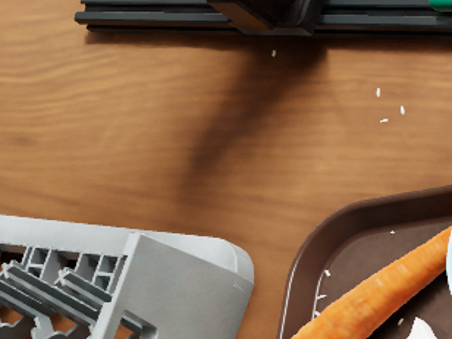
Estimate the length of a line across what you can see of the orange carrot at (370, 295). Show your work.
Real size: about 2.6 cm
Edges: (359, 283), (389, 316)
Apparent size = sqrt((389 - 359)^2 + (316 - 283)^2) = 45 px
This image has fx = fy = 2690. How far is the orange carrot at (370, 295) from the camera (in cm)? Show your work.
Distance from the camera = focal length * real size / apparent size = 2690 * 2.6 / 45 = 155.4 cm
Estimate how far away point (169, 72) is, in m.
1.78
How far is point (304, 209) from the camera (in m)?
1.64
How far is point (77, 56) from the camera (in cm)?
185.1
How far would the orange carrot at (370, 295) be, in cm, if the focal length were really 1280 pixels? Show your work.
Distance from the camera = focal length * real size / apparent size = 1280 * 2.6 / 45 = 74.0 cm
